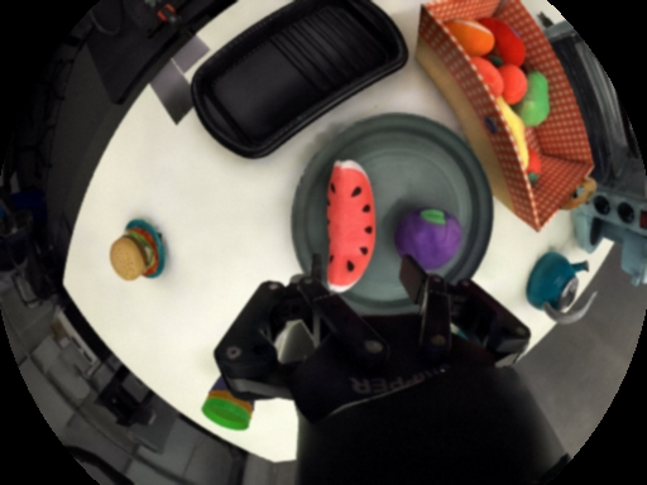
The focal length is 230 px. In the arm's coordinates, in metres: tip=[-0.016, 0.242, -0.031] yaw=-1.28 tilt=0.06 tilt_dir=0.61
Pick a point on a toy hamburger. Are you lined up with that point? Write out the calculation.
Toy hamburger: at (132, 245)
Spot straight below the gripper: (352, 240)
Gap right in the image: about -0.287 m
Gap up in the image: about -0.014 m
Image right, in the arm's axes = (cos(yaw), sin(yaw)) = (cos(-1.28), sin(-1.28)) = (0.287, -0.958)
Image up, in the arm's axes = (-sin(yaw), cos(yaw)) = (0.958, 0.287)
Move = gap right * image right + gap up * image up = -0.287 * (0.287, -0.958) + (-0.014) * (0.958, 0.287) = (-0.096, 0.271) m
New position = tip + move = (-0.016, 0.242) + (-0.096, 0.271) = (-0.112, 0.513) m
Distance to move = sqrt((-0.096)^2 + 0.271^2) = 0.288 m
Lined up (within 0.02 m)? 0.288 >= 0.02, so no
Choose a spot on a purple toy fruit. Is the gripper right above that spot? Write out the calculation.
Purple toy fruit: at (445, 233)
Spot straight below the gripper: (352, 240)
Gap right in the image: about 0.095 m
Gap up in the image: about 0.014 m
Image right, in the arm's axes = (cos(yaw), sin(yaw)) = (cos(-1.28), sin(-1.28)) = (0.287, -0.958)
Image up, in the arm's axes = (-sin(yaw), cos(yaw)) = (0.958, 0.287)
Move = gap right * image right + gap up * image up = 0.095 * (0.287, -0.958) + 0.014 * (0.958, 0.287) = (0.041, -0.087) m
New position = tip + move = (-0.016, 0.242) + (0.041, -0.087) = (0.025, 0.155) m
Distance to move = sqrt(0.041^2 + (-0.087)^2) = 0.096 m
Lined up (within 0.02 m)? 0.096 >= 0.02, so no
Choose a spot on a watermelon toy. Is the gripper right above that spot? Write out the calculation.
Watermelon toy: at (343, 200)
Spot straight below the gripper: (352, 240)
Gap right in the image: about -0.011 m
Gap up in the image: about 0.039 m
Image right, in the arm's axes = (cos(yaw), sin(yaw)) = (cos(-1.28), sin(-1.28)) = (0.287, -0.958)
Image up, in the arm's axes = (-sin(yaw), cos(yaw)) = (0.958, 0.287)
Move = gap right * image right + gap up * image up = -0.011 * (0.287, -0.958) + 0.039 * (0.958, 0.287) = (0.034, 0.022) m
New position = tip + move = (-0.016, 0.242) + (0.034, 0.022) = (0.018, 0.264) m
Distance to move = sqrt(0.034^2 + 0.022^2) = 0.040 m
Lined up (within 0.02 m)? 0.040 >= 0.02, so no
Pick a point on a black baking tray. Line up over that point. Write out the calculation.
Black baking tray: at (255, 68)
Spot straight below the gripper: (352, 240)
Gap right in the image: about -0.117 m
Gap up in the image: about 0.201 m
Image right, in the arm's axes = (cos(yaw), sin(yaw)) = (cos(-1.28), sin(-1.28)) = (0.287, -0.958)
Image up, in the arm's axes = (-sin(yaw), cos(yaw)) = (0.958, 0.287)
Move = gap right * image right + gap up * image up = -0.117 * (0.287, -0.958) + 0.201 * (0.958, 0.287) = (0.159, 0.170) m
New position = tip + move = (-0.016, 0.242) + (0.159, 0.170) = (0.143, 0.412) m
Distance to move = sqrt(0.159^2 + 0.170^2) = 0.233 m
Lined up before the move (within 0.02 m)? 0.233 >= 0.02, so no
